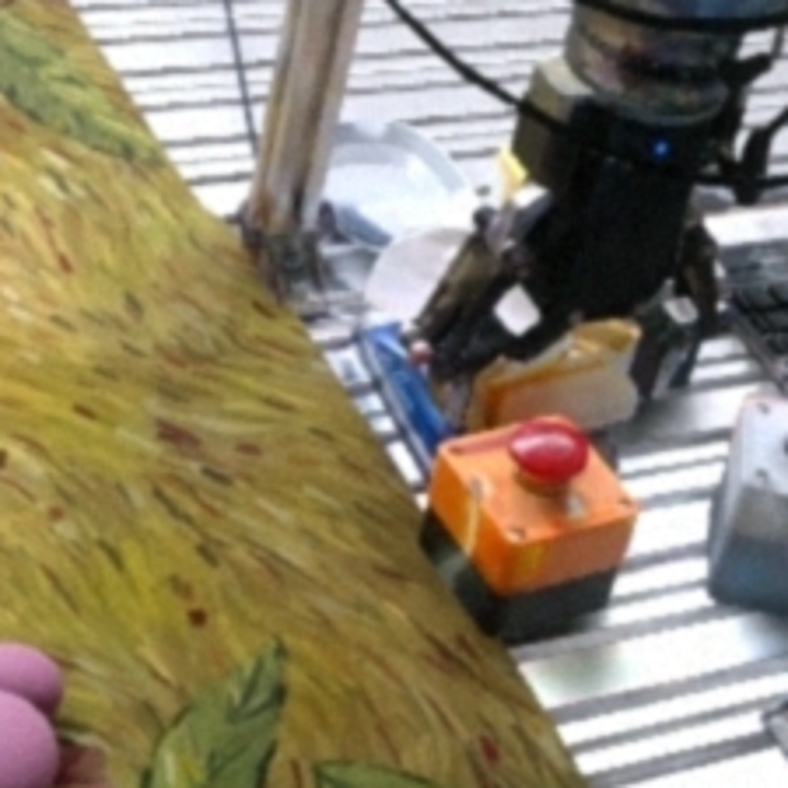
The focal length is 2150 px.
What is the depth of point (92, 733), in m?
0.936
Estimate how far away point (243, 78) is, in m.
1.385
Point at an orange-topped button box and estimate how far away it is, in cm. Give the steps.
Position in the image: (516, 520)
Edges: (424, 554), (629, 496)
Span in the image = √((629 − 424)² + (554 − 496)²) = 213 px
Physical span ≈ 10.7 cm
Distance from the camera = focal length × physical span / span in the image = 2150 × 10.7 / 213 = 108.0 cm
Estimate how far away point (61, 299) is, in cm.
117.3
